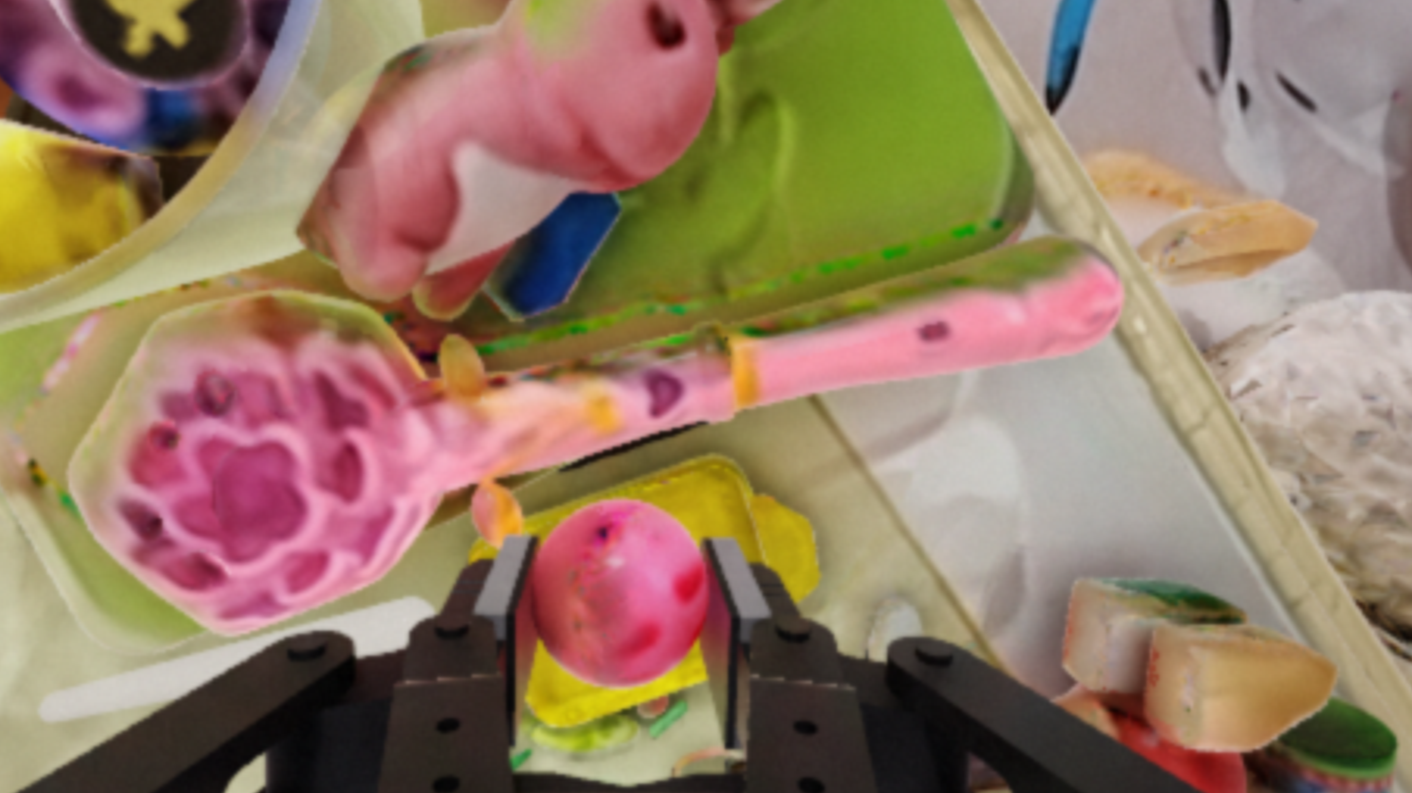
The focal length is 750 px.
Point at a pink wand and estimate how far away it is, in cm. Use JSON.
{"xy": [248, 416], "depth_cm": 18.2}
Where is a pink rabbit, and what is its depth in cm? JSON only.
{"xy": [582, 76], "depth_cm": 14.3}
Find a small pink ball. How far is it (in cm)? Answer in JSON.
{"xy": [626, 632], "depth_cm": 12.5}
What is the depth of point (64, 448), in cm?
21.7
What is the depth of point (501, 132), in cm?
15.4
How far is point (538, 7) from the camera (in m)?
0.144
